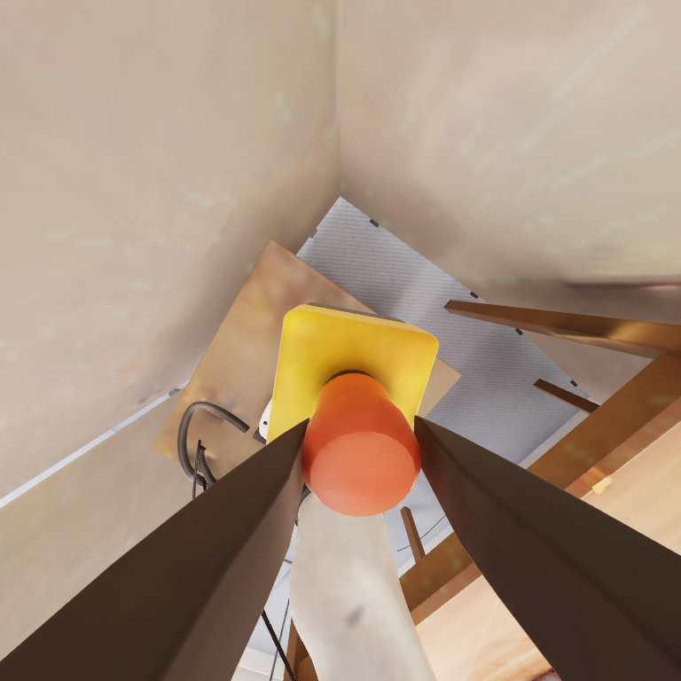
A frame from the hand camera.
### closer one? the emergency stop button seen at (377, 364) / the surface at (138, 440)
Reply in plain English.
It's the emergency stop button seen at (377, 364).

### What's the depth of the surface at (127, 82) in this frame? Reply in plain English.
It's about 15.6 cm away.

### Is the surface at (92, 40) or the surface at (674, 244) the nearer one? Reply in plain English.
That would be the surface at (92, 40).

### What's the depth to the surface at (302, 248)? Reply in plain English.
I'd estimate 87.1 cm.

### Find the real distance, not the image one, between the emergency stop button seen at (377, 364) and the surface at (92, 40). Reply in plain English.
Somewhere around 27.0 cm.

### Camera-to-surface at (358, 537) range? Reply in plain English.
Roughly 20.5 cm.

